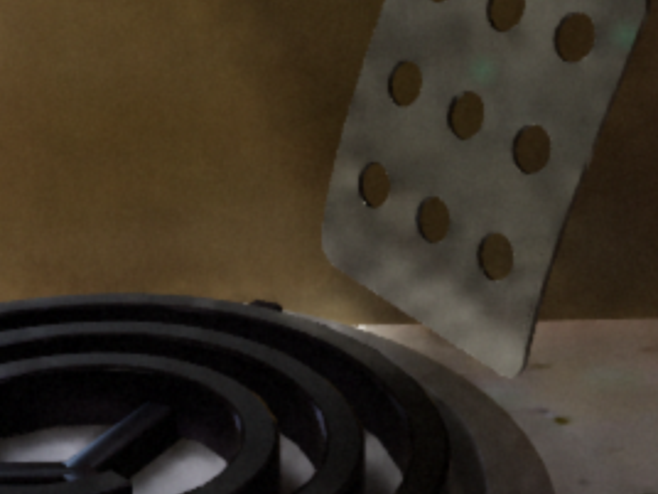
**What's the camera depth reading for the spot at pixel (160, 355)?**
27.9 centimeters.

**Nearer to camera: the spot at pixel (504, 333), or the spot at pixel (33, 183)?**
The spot at pixel (504, 333).

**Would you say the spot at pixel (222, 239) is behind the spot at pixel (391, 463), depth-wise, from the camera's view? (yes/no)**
Yes.

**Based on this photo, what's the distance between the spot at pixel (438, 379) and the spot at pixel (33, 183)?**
8.5 centimeters.

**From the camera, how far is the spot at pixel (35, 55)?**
30.6 centimeters.

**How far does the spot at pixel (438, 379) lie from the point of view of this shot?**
27.5 centimeters.

